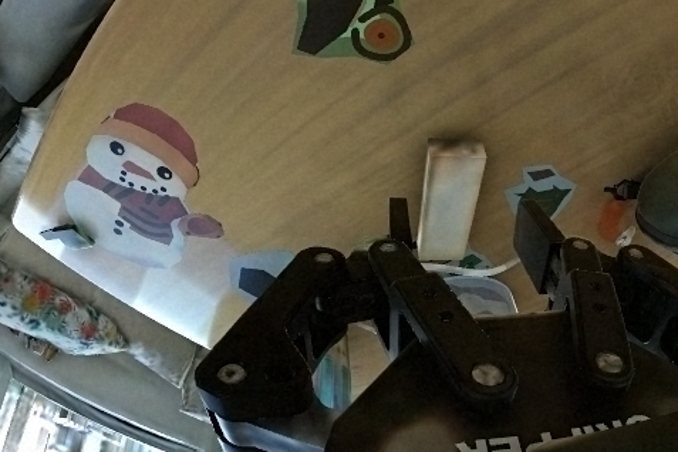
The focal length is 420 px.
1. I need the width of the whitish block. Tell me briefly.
Width-wise, the whitish block comes in at 2.7 cm.
